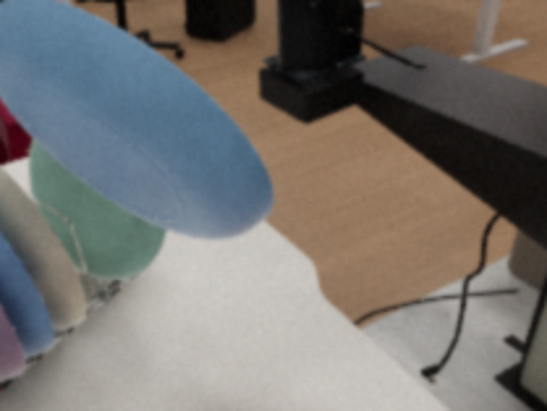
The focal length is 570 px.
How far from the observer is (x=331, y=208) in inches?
79.01

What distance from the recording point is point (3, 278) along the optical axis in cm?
37.8

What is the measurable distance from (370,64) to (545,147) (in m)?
0.245

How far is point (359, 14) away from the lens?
68.2 cm

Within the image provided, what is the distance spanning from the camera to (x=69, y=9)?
23.6 cm

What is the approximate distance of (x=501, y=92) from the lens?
2.278 ft

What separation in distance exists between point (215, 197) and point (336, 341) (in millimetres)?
300

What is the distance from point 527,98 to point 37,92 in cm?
56.2

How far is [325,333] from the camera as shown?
553mm

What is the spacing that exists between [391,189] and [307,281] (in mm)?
1548

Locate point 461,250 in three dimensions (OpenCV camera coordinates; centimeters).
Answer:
(51.1, 11.3, 186.3)

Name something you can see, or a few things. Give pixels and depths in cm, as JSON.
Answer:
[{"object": "blue plate", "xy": [92, 69], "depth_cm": 23.6}]

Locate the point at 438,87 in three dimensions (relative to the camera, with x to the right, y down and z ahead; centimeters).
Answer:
(17.8, -14.0, 70.6)

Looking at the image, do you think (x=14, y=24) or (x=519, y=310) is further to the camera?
(x=519, y=310)

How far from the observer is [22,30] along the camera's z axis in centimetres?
24.5

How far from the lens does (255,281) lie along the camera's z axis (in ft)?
1.973
